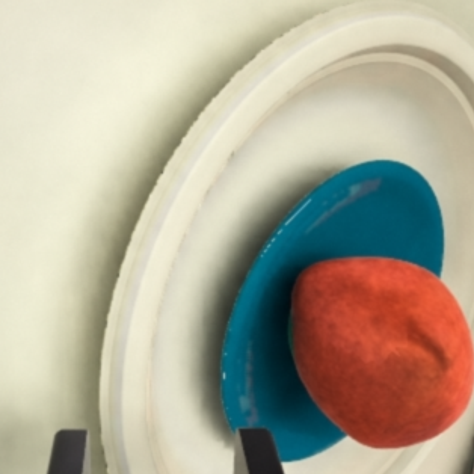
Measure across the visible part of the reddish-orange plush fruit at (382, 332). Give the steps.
Actual size ≈ 5.0 cm
Opposite edges: (382, 258), (382, 447)
Apparent size = 447 - 258 = 189 px
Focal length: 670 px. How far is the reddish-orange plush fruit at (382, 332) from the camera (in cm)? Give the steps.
Depth = focal length * actual size / apparent size = 670 * 5.0 / 189 = 17.7 cm
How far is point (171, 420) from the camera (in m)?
0.19
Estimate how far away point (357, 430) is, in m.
0.18
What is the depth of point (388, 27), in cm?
17.0
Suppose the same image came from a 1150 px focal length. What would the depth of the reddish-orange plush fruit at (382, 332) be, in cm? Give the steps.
Depth = focal length * actual size / apparent size = 1150 * 5.0 / 189 = 30.4 cm
